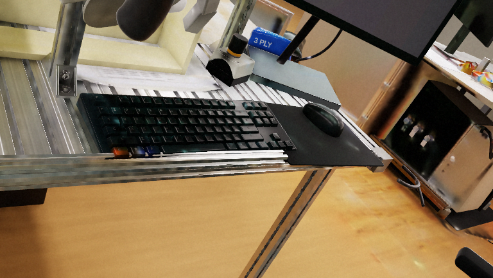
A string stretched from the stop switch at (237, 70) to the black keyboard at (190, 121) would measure 24.0 centimetres.
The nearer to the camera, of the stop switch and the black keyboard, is the black keyboard.
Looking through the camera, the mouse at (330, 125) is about 88.2 centimetres away.
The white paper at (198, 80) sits 83.7 centimetres from the camera.
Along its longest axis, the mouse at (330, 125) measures 10.0 centimetres.
